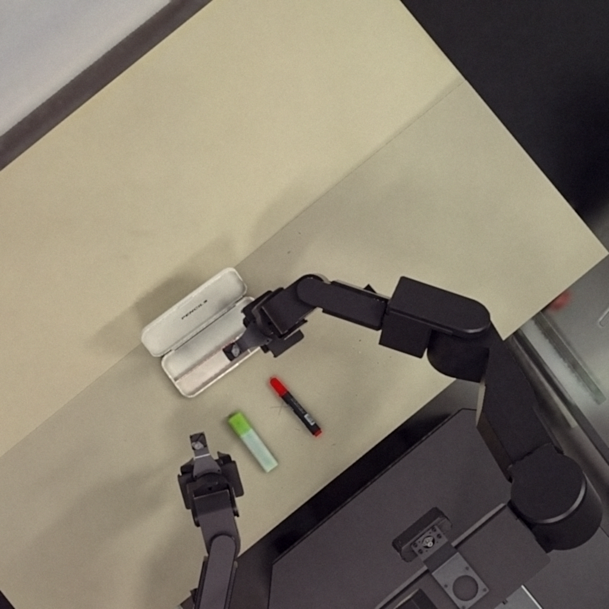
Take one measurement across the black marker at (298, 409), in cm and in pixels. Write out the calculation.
True span ≈ 9.3 cm
Edges: (284, 393), (319, 434)
Apparent span = √((319 - 284)² + (434 - 393)²) = 54 px
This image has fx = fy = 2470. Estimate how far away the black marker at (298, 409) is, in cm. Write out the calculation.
Distance from the camera = focal length · true span / apparent span = 2470 · 9.3 / 54 = 425.4 cm
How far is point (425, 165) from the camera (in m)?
4.335
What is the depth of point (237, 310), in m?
4.317
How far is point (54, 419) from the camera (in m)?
4.305
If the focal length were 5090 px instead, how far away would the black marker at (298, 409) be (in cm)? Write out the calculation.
Distance from the camera = focal length · true span / apparent span = 5090 · 9.3 / 54 = 876.6 cm
